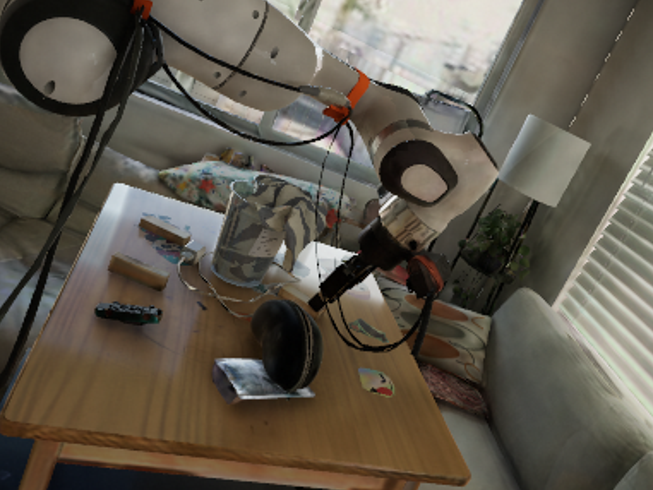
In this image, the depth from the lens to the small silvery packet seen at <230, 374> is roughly 66.8 cm.
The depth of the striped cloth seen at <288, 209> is 82.9 cm.
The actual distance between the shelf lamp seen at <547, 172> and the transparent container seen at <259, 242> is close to 152.2 cm.
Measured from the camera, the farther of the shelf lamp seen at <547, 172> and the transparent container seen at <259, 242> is the shelf lamp.
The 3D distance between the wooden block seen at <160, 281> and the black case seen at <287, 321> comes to 20.3 cm.
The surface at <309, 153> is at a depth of 247.4 cm.
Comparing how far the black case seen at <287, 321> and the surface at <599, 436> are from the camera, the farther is the surface at <599, 436>.
